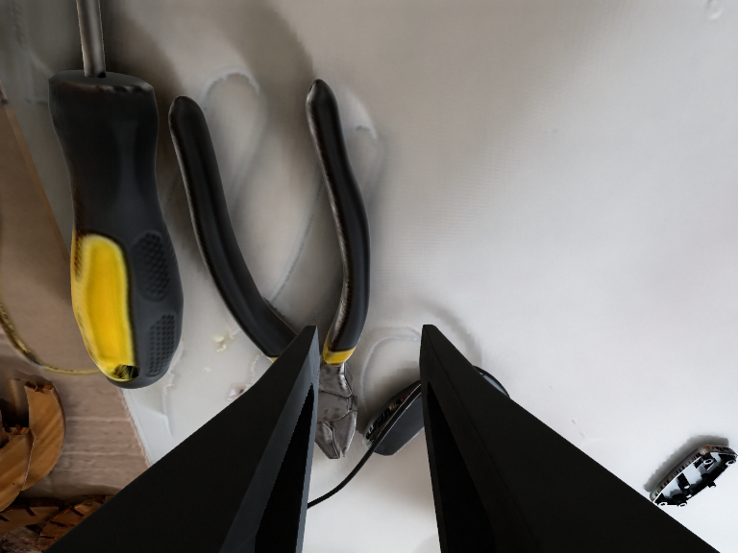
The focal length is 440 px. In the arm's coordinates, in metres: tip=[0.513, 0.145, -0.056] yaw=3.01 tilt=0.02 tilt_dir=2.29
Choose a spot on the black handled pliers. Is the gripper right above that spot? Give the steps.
Black handled pliers: at (324, 104)
Spot straight below the gripper: (367, 288)
Offset right in the image ≈ -0.011 m
Offset up in the image ≈ 0.056 m
Image right, in the arm's axes = (cos(yaw), sin(yaw)) = (cos(3.01), sin(3.01)) = (-0.991, 0.131)
Image up, in the arm's axes = (-sin(yaw), cos(yaw)) = (-0.131, -0.991)
Move = offset right × image right + offset up × image up = -0.011 × (-0.991, 0.131) + 0.056 × (-0.131, -0.991) = (0.004, -0.057) m
Target = tip + move = (0.513, 0.145) + (0.004, -0.057) = (0.517, 0.088) m
Length of the move = √(0.004² + (-0.057)²) = 0.057 m
Lined up (within 0.02 m)? 0.057 ≥ 0.02, so no
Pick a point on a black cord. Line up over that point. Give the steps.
Black cord: at (399, 410)
Spot straight below the gripper: (367, 288)
Offset right in the image ≈ 0.012 m
Offset up in the image ≈ -0.058 m
Image right, in the arm's axes = (cos(yaw), sin(yaw)) = (cos(3.01), sin(3.01)) = (-0.991, 0.131)
Image up, in the arm's axes = (-sin(yaw), cos(yaw)) = (-0.131, -0.991)
Move = offset right × image right + offset up × image up = 0.012 × (-0.991, 0.131) + (-0.058) × (-0.131, -0.991) = (-0.004, 0.059) m
Target = tip + move = (0.513, 0.145) + (-0.004, 0.059) = (0.509, 0.204) m
Length of the move = √((-0.004)² + 0.059²) = 0.059 m
Already lined up (within 0.02 m)? 0.059 ≥ 0.02, so no
